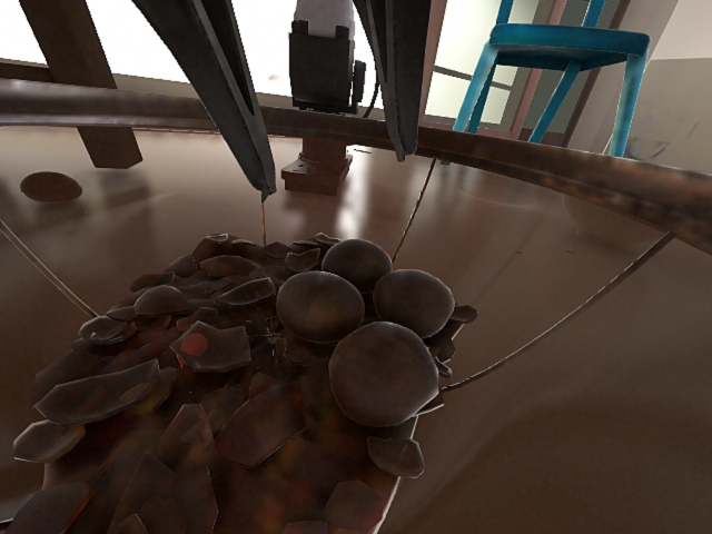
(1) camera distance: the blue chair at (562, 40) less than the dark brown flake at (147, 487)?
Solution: No
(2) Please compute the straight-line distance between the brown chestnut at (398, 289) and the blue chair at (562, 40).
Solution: 75.2 centimeters
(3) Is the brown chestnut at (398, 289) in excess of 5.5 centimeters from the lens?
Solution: Yes
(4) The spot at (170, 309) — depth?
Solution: 9.2 centimeters
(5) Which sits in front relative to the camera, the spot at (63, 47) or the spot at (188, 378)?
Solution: The spot at (188, 378)
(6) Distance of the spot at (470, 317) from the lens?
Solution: 9.7 centimeters
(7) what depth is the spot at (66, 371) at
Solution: 7.0 centimeters
